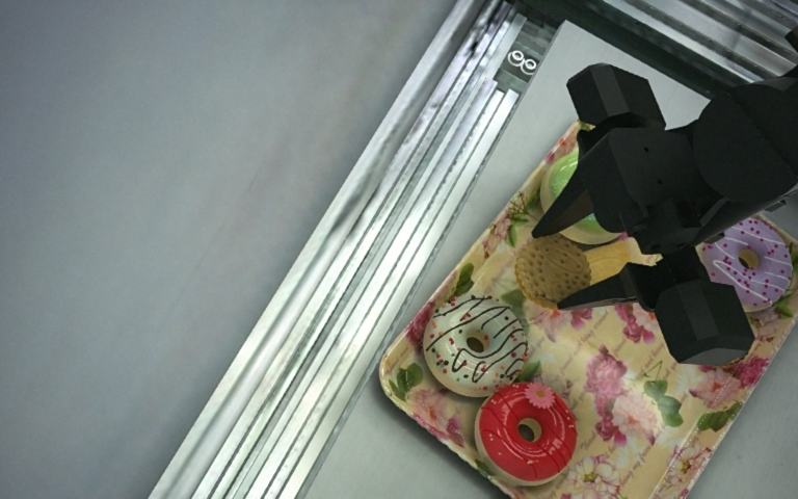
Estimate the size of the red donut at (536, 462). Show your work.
True size ≈ 6.6 cm
Edges: (489, 397), (563, 470)
Apparent size = √((563 - 489)² + (470 - 397)²) = 104 px
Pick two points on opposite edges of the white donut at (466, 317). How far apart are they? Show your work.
True size ≈ 6.8 cm
Edges: (436, 377), (513, 312)
Apparent size = √((513 - 436)² + (377 - 312)²) = 101 px
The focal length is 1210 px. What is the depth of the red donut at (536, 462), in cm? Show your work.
Distance from the camera = focal length × true size / apparent size = 1210 × 6.6 / 104 = 76.8 cm
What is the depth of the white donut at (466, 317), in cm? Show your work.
Distance from the camera = focal length × true size / apparent size = 1210 × 6.8 / 101 = 81.5 cm
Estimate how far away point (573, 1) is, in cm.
99.0
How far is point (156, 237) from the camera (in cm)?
39.7
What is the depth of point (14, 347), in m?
0.31
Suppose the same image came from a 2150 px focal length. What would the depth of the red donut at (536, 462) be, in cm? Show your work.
Distance from the camera = focal length × true size / apparent size = 2150 × 6.6 / 104 = 136.4 cm
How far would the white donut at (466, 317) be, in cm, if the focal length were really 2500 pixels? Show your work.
Distance from the camera = focal length × true size / apparent size = 2500 × 6.8 / 101 = 168.3 cm
